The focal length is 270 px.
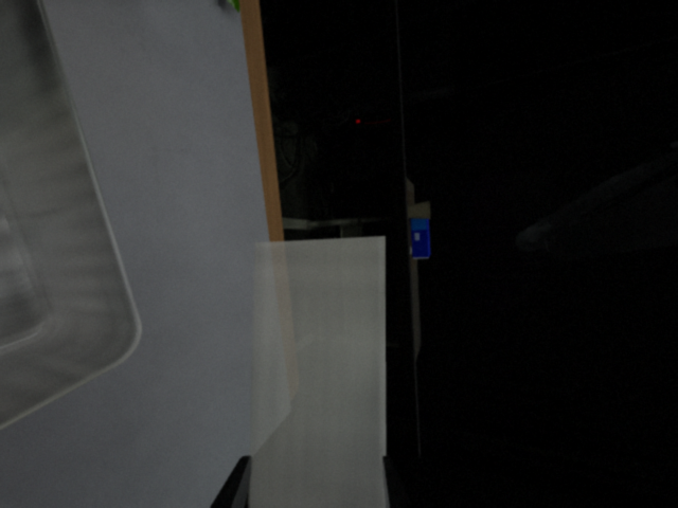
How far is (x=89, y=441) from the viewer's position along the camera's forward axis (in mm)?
212

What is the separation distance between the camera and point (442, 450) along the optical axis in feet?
3.732

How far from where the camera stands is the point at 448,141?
1.754 meters

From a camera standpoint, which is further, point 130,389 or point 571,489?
point 571,489

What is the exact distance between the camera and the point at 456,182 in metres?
1.842

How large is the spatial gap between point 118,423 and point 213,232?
0.200m

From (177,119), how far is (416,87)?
165.3cm

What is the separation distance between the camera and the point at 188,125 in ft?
0.985

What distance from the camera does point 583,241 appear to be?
0.077 meters

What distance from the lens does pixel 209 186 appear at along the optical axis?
12.73 inches

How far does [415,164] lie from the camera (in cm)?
168.8

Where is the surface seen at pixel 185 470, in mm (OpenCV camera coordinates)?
(-161, 228, 284)

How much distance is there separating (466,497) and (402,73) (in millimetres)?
1884

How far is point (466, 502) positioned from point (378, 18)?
2.181m

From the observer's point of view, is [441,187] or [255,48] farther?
[441,187]

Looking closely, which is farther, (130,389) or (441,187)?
(441,187)

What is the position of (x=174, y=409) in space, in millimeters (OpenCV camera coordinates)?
(-168, 158, 275)
